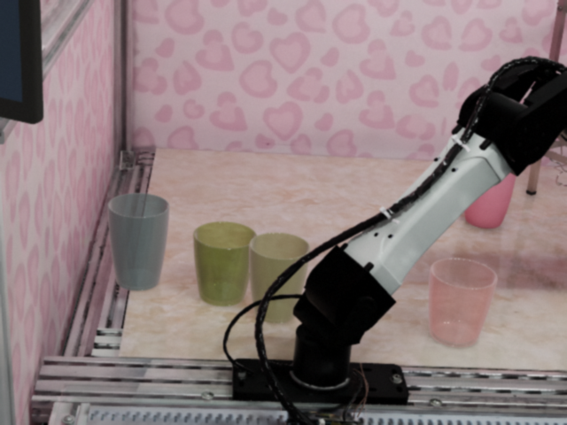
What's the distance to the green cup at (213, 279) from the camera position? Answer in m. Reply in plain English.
It's about 1.24 m away.
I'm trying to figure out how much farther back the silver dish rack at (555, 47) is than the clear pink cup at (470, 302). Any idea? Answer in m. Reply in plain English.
The silver dish rack at (555, 47) is 0.42 m farther back.
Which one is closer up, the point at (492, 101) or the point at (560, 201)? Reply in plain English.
Looks like the point at (492, 101).
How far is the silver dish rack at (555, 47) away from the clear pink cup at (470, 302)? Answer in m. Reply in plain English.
My estimate is 0.61 m.
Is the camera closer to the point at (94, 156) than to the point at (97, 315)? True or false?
false
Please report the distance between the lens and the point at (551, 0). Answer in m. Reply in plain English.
Looks like 1.75 m.
